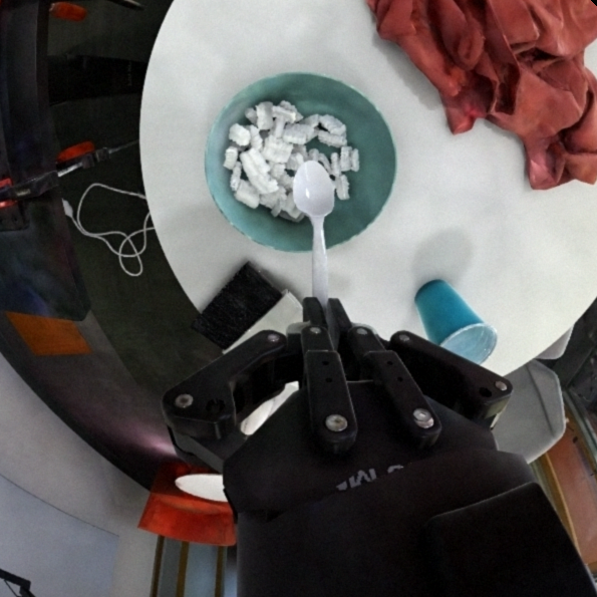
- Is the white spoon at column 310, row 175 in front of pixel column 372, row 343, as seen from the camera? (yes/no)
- no
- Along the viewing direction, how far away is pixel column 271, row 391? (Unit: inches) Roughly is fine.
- Somewhere near 5 inches.
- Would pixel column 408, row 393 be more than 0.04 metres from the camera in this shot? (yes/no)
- yes
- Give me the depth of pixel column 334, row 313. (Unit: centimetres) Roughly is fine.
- Roughly 15 centimetres from the viewpoint.
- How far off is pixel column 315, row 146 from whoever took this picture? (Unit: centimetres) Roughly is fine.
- The depth is 29 centimetres.
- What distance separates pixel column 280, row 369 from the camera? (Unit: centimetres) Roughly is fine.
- 12 centimetres or so.
